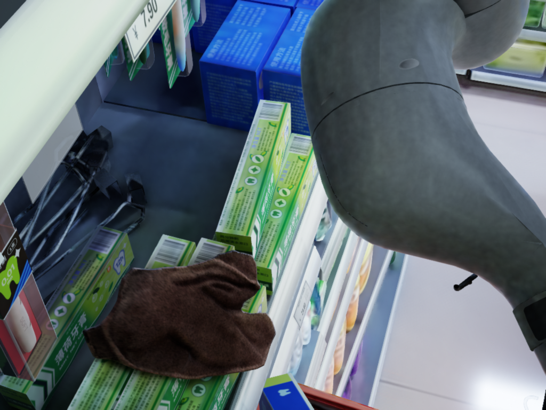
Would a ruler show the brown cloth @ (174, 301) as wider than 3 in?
Yes.
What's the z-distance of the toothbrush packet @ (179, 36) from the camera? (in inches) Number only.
26.4
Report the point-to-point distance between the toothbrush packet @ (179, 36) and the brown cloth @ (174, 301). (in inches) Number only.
9.6
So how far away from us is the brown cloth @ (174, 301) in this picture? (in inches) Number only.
23.5
